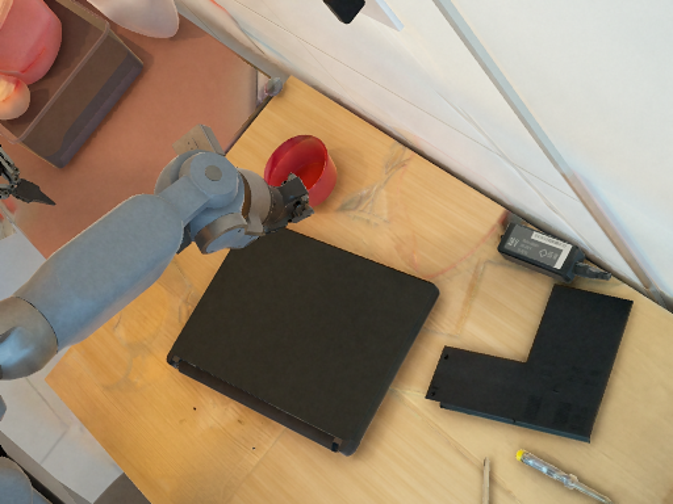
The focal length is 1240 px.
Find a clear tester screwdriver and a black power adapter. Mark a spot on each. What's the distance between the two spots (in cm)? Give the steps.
Clear tester screwdriver: at (543, 467), depth ≈ 138.7 cm
Black power adapter: at (523, 250), depth ≈ 150.6 cm
Gap in the image plane ≈ 24.4 cm
Depth gap = 150.6 - 138.7 = 11.9 cm
Straight-line distance = sqrt(gap in the image plane^2 + depth gap^2) = sqrt(24.4^2 + 11.9^2) = 27.1 cm
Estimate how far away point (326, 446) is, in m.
1.531
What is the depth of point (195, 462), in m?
1.648
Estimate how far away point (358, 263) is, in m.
1.626
